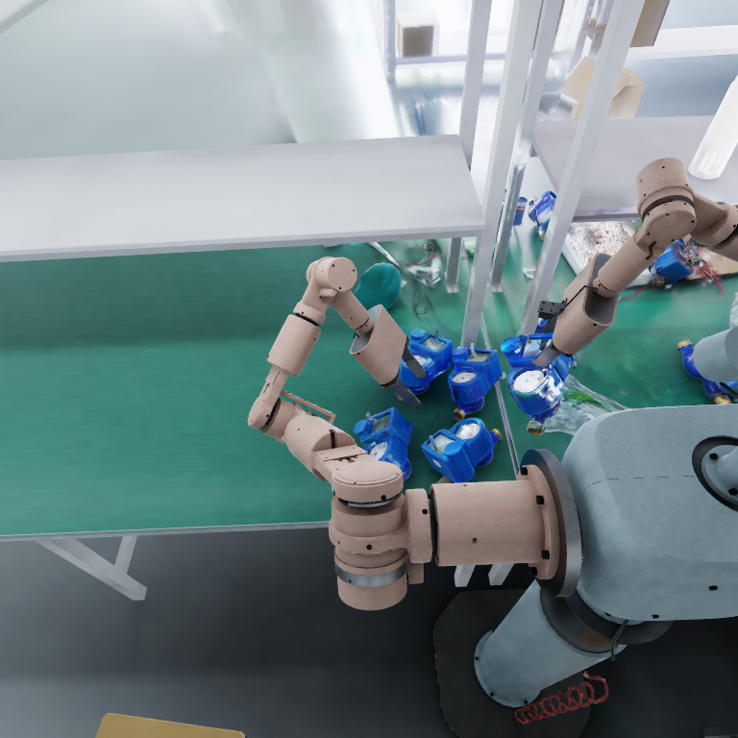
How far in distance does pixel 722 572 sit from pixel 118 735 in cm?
128.1

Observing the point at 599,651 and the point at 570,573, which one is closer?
the point at 570,573

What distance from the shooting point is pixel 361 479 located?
0.529 meters

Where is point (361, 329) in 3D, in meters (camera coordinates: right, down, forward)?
(-0.014, -0.079, 0.947)

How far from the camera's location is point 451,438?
41.94 inches

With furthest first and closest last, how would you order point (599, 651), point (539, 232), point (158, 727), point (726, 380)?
point (539, 232) → point (158, 727) → point (599, 651) → point (726, 380)

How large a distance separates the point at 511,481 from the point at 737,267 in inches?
57.92

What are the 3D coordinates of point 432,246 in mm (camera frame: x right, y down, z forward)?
(221, -423, 1641)

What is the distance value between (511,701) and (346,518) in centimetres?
129.1

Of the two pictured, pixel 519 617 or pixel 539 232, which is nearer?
pixel 519 617

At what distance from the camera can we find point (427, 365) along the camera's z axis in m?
1.192

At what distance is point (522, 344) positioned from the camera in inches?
37.31

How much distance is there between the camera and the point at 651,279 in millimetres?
1486

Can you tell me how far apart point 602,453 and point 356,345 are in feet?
1.737

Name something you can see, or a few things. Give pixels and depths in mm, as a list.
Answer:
- white flask [725, 129]: 937 mm
- blue water meter [467, 449]: 1035 mm

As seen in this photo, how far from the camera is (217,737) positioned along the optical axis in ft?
3.524

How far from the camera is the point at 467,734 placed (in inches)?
54.37

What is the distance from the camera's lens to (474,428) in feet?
3.589
